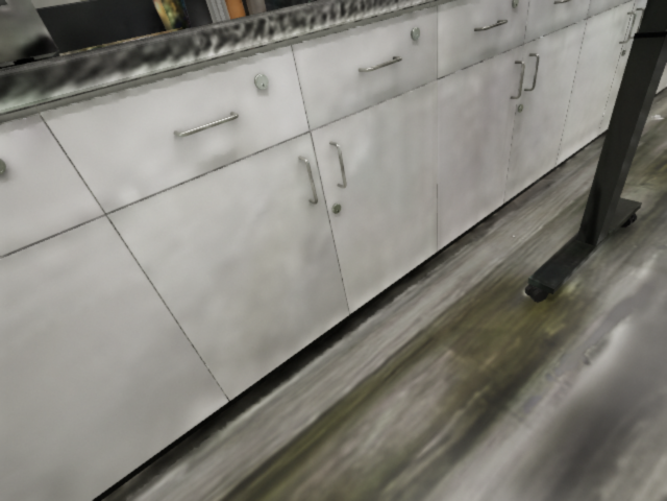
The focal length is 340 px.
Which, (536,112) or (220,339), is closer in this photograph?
(220,339)

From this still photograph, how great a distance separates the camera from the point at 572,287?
43.14 inches

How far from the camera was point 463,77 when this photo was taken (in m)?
0.919

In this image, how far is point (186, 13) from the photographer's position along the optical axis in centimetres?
89.0

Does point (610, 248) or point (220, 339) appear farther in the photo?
point (610, 248)

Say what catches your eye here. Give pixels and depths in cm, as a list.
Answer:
- drawer (155, 121): 53.0 cm

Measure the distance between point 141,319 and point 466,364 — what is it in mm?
817

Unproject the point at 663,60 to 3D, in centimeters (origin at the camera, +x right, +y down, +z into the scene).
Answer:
(79.2, -45.6, 81.3)

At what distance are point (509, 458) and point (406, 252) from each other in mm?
581

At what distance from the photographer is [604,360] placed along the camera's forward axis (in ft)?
2.909

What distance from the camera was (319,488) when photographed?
2.518 ft

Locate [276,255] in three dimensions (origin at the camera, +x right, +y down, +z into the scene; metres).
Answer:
(-0.129, 0.011, 0.771)

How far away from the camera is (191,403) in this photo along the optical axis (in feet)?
2.586

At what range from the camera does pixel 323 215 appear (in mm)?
810

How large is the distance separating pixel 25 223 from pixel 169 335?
12.25 inches

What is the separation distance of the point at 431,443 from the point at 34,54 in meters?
1.047

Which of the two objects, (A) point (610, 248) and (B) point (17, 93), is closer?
(B) point (17, 93)

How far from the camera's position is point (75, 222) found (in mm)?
519
